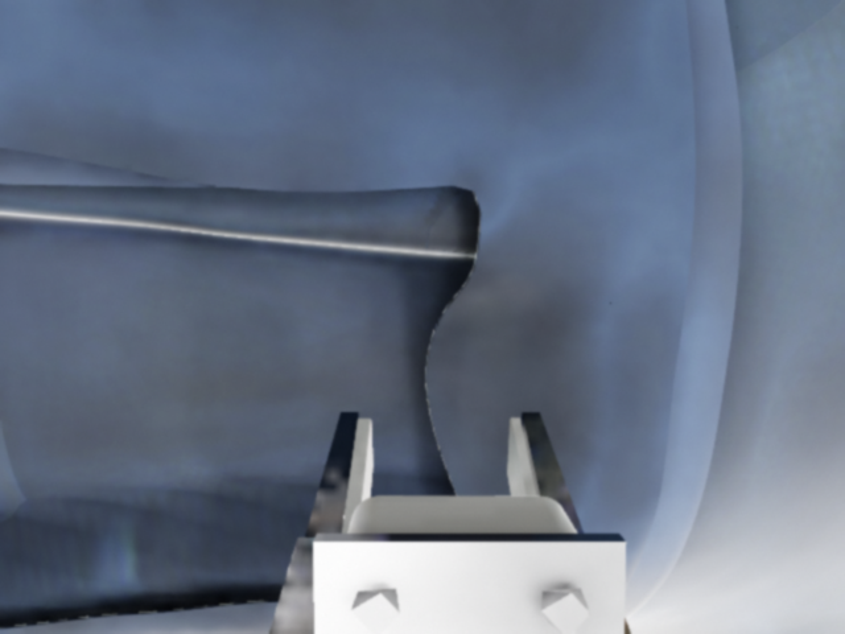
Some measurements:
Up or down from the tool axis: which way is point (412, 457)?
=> down
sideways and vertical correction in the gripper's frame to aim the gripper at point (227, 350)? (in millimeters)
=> 54mm left, 10mm up
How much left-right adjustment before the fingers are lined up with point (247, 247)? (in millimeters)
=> 47mm left
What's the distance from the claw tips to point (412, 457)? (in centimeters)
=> 4.7cm
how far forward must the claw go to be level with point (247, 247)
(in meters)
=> 0.030m
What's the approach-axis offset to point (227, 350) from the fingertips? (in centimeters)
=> 2.5cm
